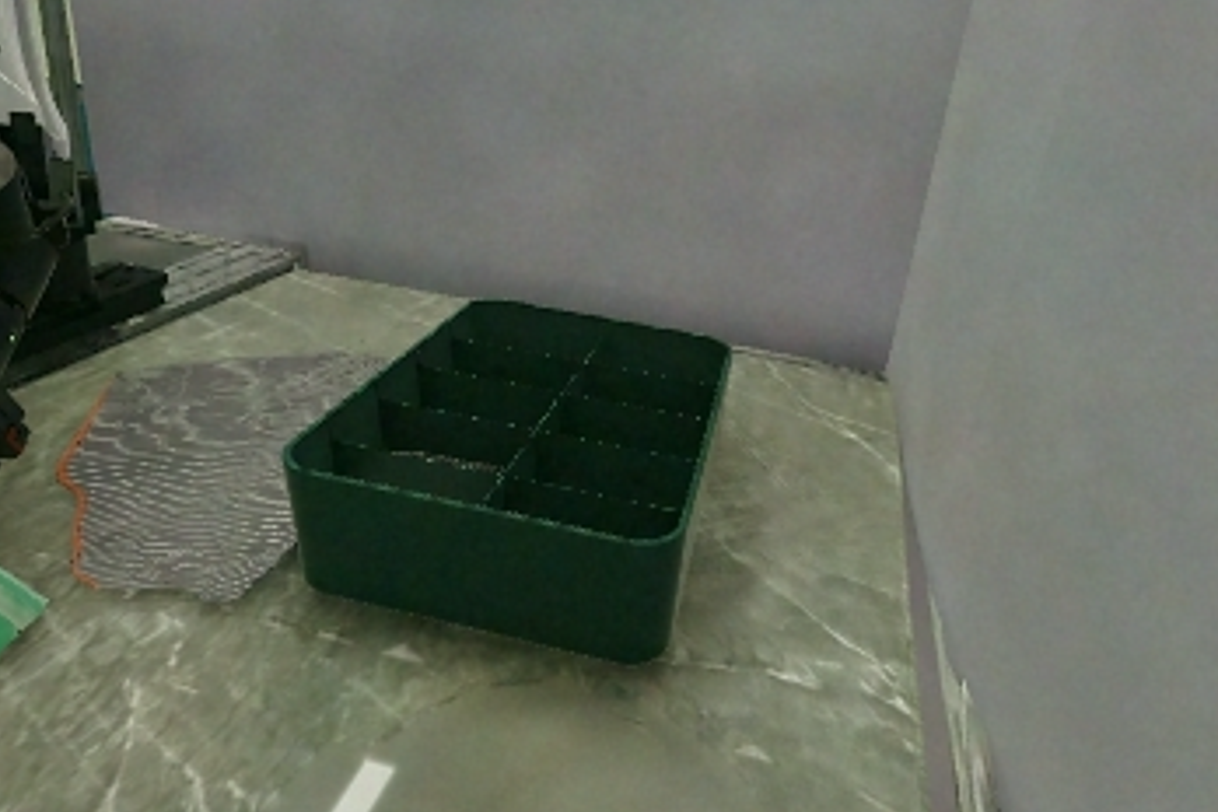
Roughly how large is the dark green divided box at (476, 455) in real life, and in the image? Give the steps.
Actual size ~ 24.8 cm
Edge pixels: (318, 418), (702, 509)
Apparent size = sqrt((702 - 318)**2 + (509 - 418)**2) = 395 px
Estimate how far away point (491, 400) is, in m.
0.612
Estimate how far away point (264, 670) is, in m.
0.420
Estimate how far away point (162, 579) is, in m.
0.464
